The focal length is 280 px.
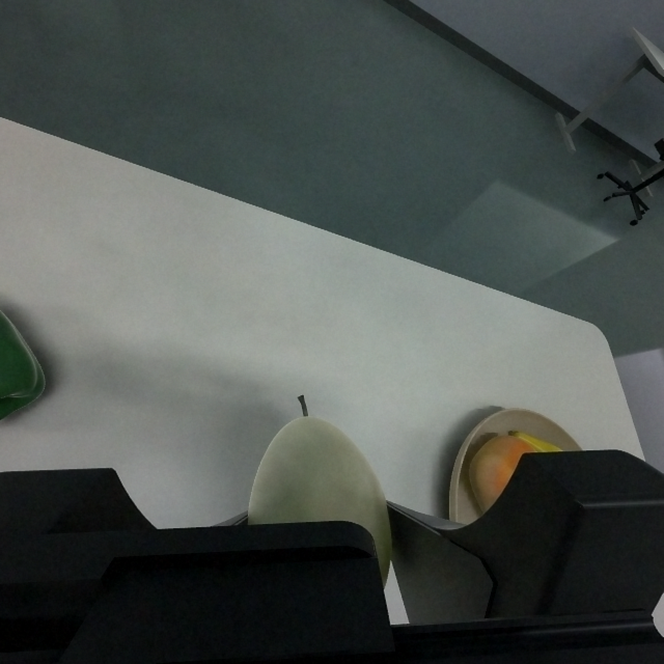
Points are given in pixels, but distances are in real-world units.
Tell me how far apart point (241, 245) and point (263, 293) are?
0.201ft

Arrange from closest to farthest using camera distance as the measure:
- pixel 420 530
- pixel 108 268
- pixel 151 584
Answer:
pixel 151 584
pixel 420 530
pixel 108 268

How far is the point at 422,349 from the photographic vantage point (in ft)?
1.11

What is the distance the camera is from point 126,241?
262 mm

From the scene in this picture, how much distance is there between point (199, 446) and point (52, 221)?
0.24 meters

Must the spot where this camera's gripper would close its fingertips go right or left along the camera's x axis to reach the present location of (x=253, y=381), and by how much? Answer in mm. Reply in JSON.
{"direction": "left", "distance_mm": 67}

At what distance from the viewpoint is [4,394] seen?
0.541 feet

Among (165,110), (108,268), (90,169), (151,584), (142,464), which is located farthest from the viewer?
(165,110)

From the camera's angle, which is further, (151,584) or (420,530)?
(420,530)

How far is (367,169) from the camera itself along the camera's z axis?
64.31 inches

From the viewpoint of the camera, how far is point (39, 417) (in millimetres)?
198

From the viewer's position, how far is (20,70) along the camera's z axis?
1099mm

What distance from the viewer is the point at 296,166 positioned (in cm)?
143.8

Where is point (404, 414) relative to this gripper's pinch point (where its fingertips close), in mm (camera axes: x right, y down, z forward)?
(84, 0, 160)

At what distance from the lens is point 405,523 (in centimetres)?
10.3

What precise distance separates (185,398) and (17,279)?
6.41 inches

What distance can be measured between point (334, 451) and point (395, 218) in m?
1.65

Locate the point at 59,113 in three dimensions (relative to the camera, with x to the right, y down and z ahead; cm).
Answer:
(-107.6, -86.3, 109.1)

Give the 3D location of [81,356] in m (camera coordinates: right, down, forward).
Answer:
(-0.198, 0.019, 0.219)

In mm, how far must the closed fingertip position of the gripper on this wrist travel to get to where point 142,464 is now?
154

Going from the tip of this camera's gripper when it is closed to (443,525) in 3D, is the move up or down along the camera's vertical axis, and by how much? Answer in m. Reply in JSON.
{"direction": "up", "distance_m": 0.031}

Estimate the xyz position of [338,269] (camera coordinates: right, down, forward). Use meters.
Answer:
(0.008, -0.077, 0.338)

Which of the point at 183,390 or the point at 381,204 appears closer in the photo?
the point at 183,390

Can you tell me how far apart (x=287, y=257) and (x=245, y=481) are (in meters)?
0.23

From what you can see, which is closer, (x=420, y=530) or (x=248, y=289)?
(x=420, y=530)

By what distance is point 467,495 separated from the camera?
0.933ft

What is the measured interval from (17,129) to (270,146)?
54.62 inches
